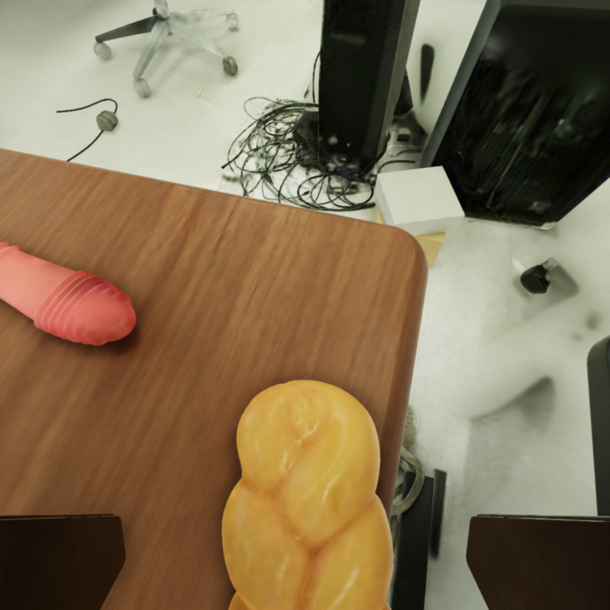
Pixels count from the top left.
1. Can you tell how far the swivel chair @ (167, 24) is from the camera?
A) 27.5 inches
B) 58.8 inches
B)
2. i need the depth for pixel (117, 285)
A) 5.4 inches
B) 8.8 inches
A)
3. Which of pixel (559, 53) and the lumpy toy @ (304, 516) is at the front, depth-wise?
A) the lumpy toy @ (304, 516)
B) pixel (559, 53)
A)
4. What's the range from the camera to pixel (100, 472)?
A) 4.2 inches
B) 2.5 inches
A)
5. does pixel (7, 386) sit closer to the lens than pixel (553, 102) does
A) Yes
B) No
A)
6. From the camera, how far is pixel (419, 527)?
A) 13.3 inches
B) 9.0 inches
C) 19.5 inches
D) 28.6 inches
D)
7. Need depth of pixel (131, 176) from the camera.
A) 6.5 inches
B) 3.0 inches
A)
